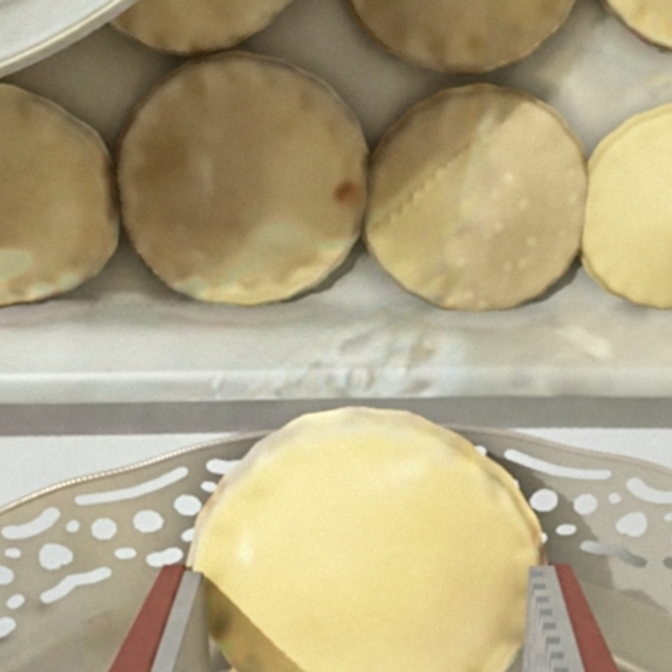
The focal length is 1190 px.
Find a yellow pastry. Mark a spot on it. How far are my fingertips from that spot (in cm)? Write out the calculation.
Where the fingertips would meet: pixel (366, 618), depth ≈ 19.1 cm
Yellow pastry: pixel (397, 562), depth ≈ 18.0 cm
Ahead = object depth − fingertip depth = 18.0 − 19.1 = -1.1 cm
Right of the fingertips ≈ 0.5 cm
Down from the fingertips ≈ -1.0 cm
Straight-line distance = √(ahead² + right² + down²) = √((-1.1)² + 0.5² + (-1.0)²) = 1.6 cm
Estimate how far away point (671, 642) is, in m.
0.228
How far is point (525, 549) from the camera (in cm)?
18.5
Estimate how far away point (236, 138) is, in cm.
26.5
